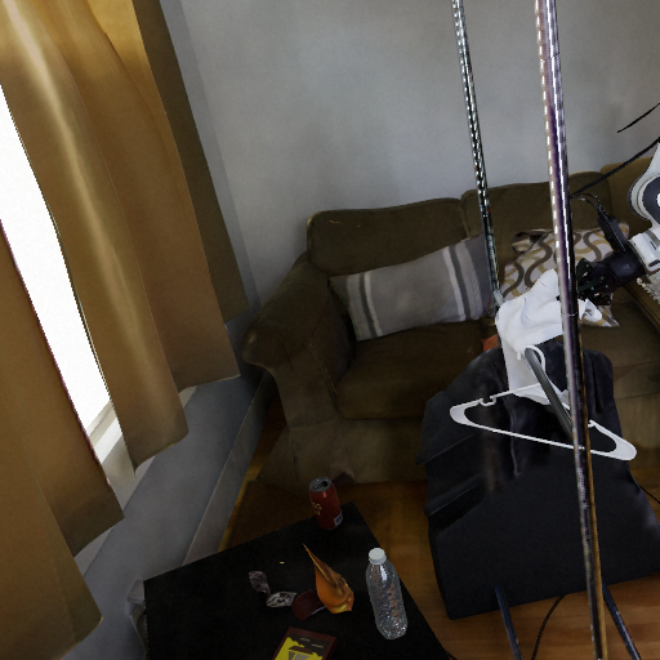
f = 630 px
which is nearer, the clear water bottle seen at <380, 576> or the clothes hanging rack seen at <575, 429>
clothes hanging rack

Which is farther from the spot the photo was taken from, the spot at <597, 596> or the spot at <647, 597>?
spot at <647, 597>

From the camera's point of view, how much farther is the white hangers seen at <458, 411> than the crumpled golden-brown wrapper seen at <333, 593> (meters)? A rough figure will do.
0.2

The dark red wrapper seen at <304, 605> — depth (meters)? A rough figure will do.
1.4

